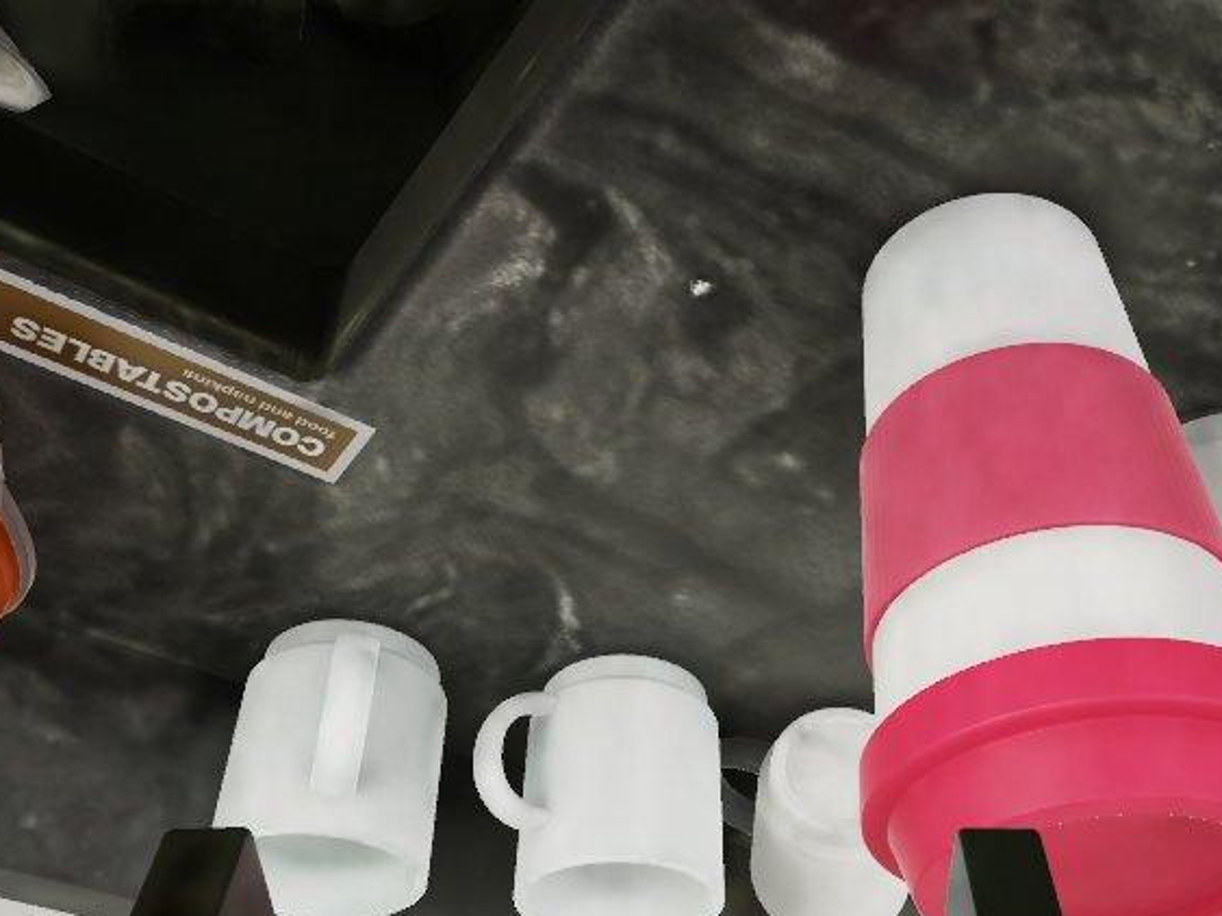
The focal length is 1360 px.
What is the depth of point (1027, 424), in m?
0.301
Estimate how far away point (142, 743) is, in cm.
51.4
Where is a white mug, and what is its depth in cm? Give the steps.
Position in the image: (654, 734)
Opposite edges: (486, 804), (720, 796)
Size in the image = sqrt((720 - 486)^2 + (804 - 796)^2) = 234 px
Actual size ≈ 8.9 cm
Distance from the camera = focal length * actual size / size in the image = 1360 * 8.9 / 234 = 51.7 cm
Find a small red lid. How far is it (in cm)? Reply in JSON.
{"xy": [1084, 749], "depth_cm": 25.1}
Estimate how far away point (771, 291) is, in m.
0.392
